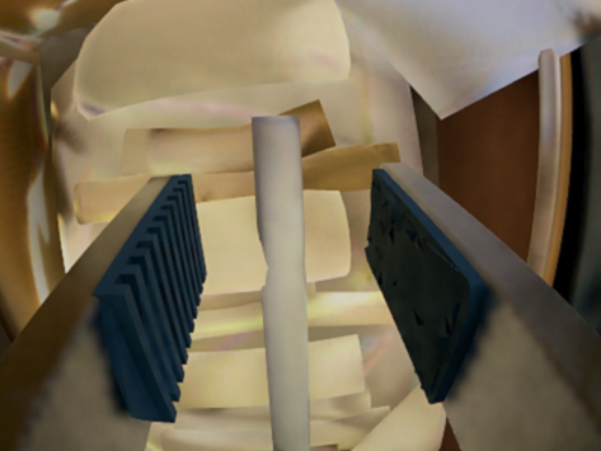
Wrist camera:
the flat tan strip at pixel (207, 142) to the white cylinder at pixel (291, 430) dist ... 11.9 centimeters
closer to viewer the spot at pixel (67, 183) vs the flat tan strip at pixel (207, 142) ... the flat tan strip at pixel (207, 142)
foreground pick, the white cylinder at pixel (291, 430) vs the spot at pixel (445, 134) ... the white cylinder at pixel (291, 430)
deeper of the spot at pixel (582, 127) and the spot at pixel (228, 441) ... the spot at pixel (228, 441)
range to the spot at pixel (221, 449) ... 15.6 centimeters
